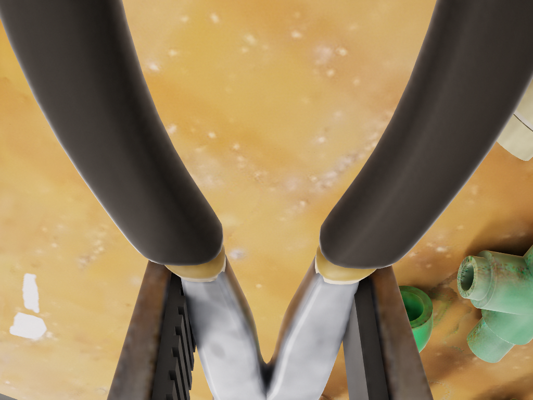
How much reach is still needed along the approach axis to get level with the green tee fitting?
0.100 meters.
How much reach is still needed along the approach axis to get level with the point at column 23, row 164?
0.125 meters.
How much reach is still needed along the approach axis to get level with the point at column 51, row 317?
0.120 meters.
How much reach is still needed along the approach axis to get level with the point at column 453, row 239?
0.122 meters.
How far left or right should I steer the arm to line up with the green tee fitting?
0.098 meters right.
